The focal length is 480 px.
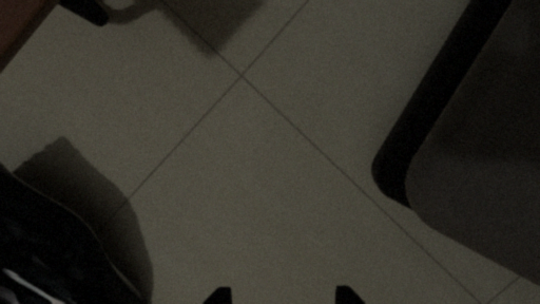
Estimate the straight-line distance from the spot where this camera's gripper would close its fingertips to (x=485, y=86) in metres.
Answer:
0.303

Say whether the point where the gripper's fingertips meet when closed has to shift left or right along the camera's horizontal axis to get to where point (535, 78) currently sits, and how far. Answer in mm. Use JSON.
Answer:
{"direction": "right", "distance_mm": 182}

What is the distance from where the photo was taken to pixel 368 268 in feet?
1.897

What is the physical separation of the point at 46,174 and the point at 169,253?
0.557 feet

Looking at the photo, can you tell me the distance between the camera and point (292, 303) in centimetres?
59.2

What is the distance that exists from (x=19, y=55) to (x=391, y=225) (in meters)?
0.462

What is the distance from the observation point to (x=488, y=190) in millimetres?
353

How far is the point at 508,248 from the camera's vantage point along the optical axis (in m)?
0.368

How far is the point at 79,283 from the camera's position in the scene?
58.0cm

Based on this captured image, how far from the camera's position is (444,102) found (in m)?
0.427

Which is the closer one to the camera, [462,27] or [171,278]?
[462,27]

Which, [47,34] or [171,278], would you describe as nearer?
[47,34]

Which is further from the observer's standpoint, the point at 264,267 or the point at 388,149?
the point at 264,267

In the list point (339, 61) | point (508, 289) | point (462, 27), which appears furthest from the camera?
point (508, 289)

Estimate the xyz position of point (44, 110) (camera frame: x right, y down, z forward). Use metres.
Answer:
(-0.255, -0.047, 0.546)

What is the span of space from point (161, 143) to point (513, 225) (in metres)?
0.365

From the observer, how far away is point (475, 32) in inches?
16.46

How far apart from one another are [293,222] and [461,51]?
0.865ft

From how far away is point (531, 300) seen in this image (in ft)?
1.907

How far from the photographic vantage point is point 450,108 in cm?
38.5

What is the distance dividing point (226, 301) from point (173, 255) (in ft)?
1.647

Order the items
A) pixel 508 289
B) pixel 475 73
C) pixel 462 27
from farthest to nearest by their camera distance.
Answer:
pixel 508 289
pixel 462 27
pixel 475 73

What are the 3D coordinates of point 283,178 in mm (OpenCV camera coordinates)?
(15, 31, 556)

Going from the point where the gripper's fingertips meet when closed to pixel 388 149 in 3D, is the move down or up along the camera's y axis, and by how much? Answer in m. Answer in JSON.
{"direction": "up", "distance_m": 0.039}

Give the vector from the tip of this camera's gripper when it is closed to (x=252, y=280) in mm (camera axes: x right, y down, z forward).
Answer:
(-24, 119, 474)

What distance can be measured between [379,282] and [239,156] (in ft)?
0.744

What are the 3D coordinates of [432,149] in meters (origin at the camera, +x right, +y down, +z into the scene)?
(0.128, -0.002, 0.380)
